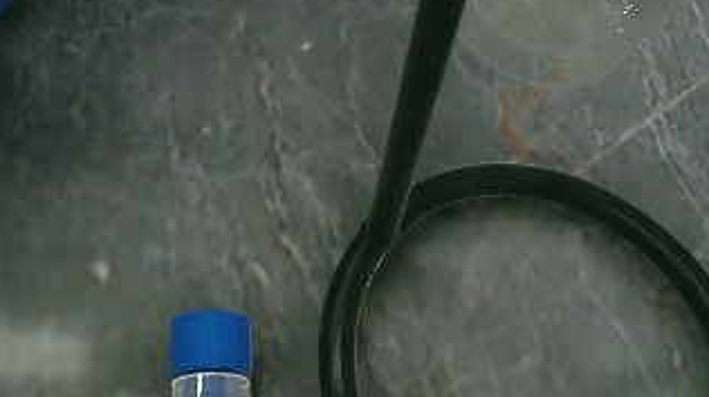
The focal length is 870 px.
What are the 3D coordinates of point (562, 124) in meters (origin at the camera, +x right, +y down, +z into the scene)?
(0.042, -0.015, 0.186)

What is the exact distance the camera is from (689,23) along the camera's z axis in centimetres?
21.1

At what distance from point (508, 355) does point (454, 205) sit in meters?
0.030

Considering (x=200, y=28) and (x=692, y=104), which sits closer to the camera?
(x=200, y=28)

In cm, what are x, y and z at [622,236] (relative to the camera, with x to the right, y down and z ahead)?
(5.1, 0.8, 17.4)

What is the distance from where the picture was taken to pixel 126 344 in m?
0.137

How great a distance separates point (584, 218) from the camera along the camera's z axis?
0.177 m

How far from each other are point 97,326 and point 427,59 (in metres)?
0.068

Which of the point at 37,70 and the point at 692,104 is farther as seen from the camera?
the point at 692,104

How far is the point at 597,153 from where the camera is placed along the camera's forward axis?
185 millimetres

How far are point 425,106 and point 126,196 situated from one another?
0.188ft

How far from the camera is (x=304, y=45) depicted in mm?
175

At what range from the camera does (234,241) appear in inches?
5.95

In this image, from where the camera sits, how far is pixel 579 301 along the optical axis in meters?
0.168

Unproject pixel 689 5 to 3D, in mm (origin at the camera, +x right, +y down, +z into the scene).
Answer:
(76, -44, 214)

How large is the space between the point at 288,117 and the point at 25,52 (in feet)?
0.165

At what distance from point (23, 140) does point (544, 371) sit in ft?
0.331

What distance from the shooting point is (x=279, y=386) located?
0.465 ft

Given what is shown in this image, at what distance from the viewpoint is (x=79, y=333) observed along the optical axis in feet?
0.443
